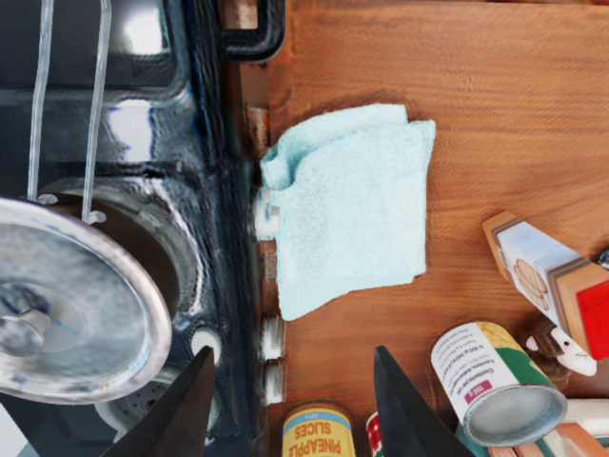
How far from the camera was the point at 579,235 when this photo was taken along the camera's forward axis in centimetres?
19.6

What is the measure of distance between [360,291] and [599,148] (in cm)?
16.7

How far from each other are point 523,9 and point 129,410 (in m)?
0.330

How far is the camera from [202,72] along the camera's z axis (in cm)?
11.2

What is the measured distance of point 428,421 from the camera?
0.060 meters

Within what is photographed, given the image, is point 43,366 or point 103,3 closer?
point 103,3

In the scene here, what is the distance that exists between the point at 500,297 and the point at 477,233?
0.206 feet

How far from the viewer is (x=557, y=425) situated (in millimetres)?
196

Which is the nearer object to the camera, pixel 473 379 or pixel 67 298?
pixel 67 298

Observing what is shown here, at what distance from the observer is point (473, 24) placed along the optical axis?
0.468 ft

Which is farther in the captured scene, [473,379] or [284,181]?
[473,379]

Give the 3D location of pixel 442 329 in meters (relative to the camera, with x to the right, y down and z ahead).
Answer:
(0.110, 0.081, 0.232)

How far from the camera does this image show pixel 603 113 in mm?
162

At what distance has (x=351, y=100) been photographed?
156 millimetres

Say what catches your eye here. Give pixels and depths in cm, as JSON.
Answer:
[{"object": "blue cloth", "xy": [333, 207], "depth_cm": 17.6}, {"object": "stove knob", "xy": [276, 367], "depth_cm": 22.3}, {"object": "saucepan", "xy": [158, 262], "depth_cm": 12.3}]

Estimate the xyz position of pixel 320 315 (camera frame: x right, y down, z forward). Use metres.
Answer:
(0.012, 0.067, 0.223)

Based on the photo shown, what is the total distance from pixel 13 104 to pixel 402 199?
0.609 feet

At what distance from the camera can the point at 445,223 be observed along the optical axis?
7.48 inches
